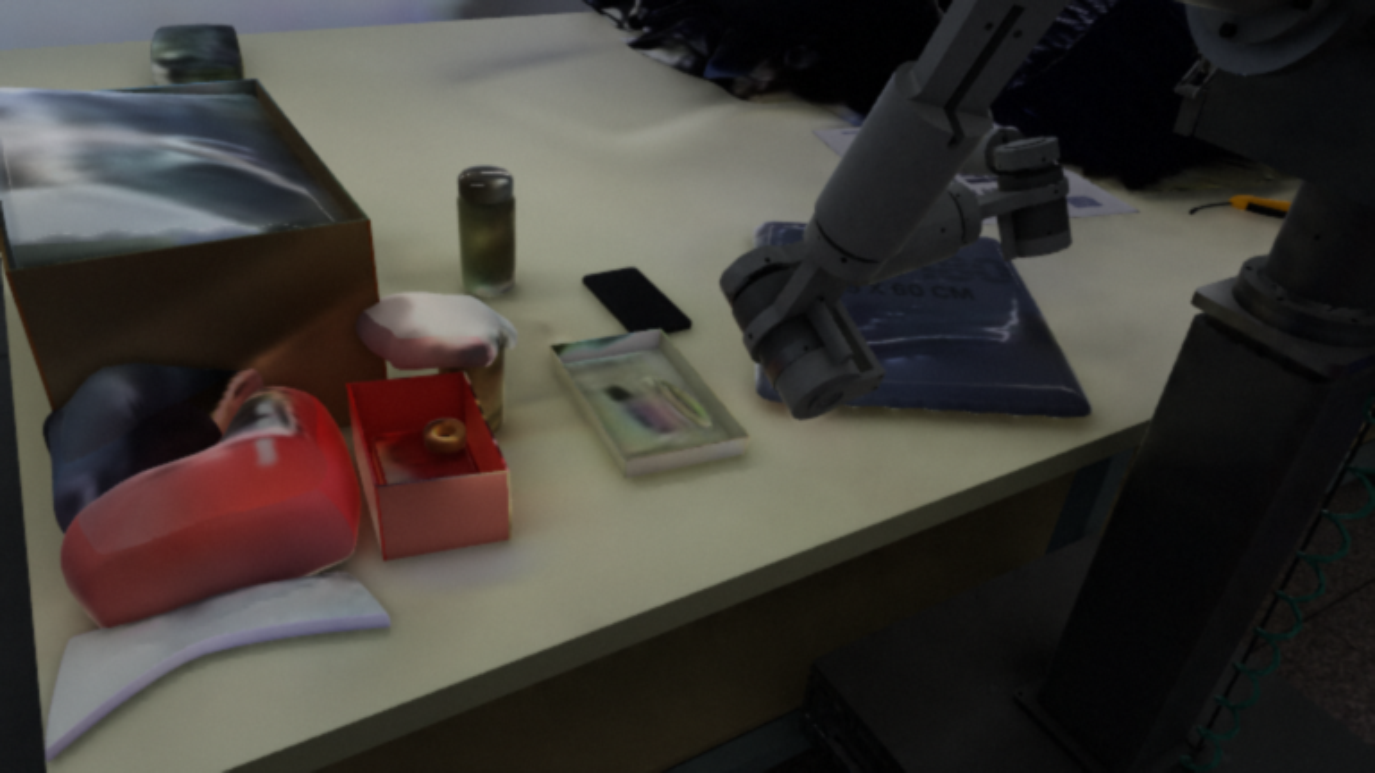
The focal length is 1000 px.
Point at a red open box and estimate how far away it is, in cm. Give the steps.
Pixel: (469, 512)
Opposite edges: (359, 473), (499, 449)
Size in pixels = √((499 - 359)² + (473 - 449)²) = 142 px
Real size ≈ 13.6 cm
Depth = focal length · real size / size in pixels = 1000 · 13.6 / 142 = 95.8 cm
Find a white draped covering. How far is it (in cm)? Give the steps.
Pixel: (452, 340)
Opposite edges: (356, 331), (515, 331)
Size in pixels = 515 - 356 = 159 px
Real size ≈ 15.8 cm
Depth = focal length · real size / size in pixels = 1000 · 15.8 / 159 = 99.4 cm
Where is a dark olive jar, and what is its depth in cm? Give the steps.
Pixel: (489, 238)
Opposite edges: (460, 247), (515, 245)
Size in pixels = √((515 - 460)² + (247 - 245)²) = 55 px
Real size ≈ 6.9 cm
Depth = focal length · real size / size in pixels = 1000 · 6.9 / 55 = 125.5 cm
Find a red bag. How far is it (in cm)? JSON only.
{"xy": [230, 528], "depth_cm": 82.2}
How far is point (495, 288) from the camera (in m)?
1.31
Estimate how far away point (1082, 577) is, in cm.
150.6
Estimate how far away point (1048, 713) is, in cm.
127.5
